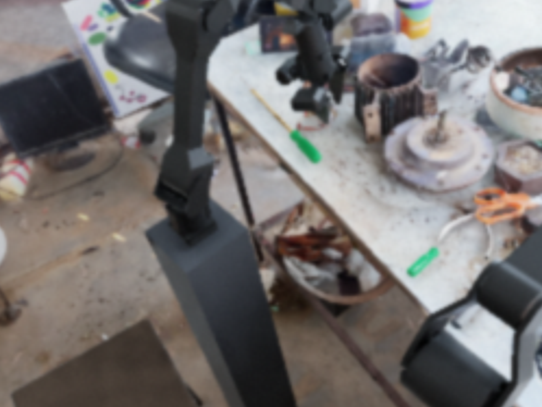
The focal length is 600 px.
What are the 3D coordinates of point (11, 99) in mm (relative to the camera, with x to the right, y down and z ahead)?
(-987, -393, 2405)

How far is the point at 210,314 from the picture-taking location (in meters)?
1.154

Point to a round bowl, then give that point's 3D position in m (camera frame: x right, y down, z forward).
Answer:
[536,99], at (0.499, -0.194, 1.116)

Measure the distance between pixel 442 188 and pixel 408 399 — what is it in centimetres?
89.1

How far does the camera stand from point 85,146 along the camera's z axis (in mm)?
2651

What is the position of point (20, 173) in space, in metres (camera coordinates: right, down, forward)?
(-1.019, -0.117, 2.539)

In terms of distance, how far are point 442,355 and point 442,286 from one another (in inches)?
20.74

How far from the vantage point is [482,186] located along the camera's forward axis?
1.080 meters

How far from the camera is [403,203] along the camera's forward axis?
1080 mm

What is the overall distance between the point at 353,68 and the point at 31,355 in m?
1.411

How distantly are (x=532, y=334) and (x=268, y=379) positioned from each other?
1.104 m

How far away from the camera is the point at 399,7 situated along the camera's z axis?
139.0 cm

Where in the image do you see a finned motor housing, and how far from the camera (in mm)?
(392, 77), 1249 mm

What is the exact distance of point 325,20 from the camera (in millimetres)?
1134

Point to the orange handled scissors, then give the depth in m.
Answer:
(519,201), 1.008 m

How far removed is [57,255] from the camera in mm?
2279

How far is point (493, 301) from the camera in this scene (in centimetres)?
41.9
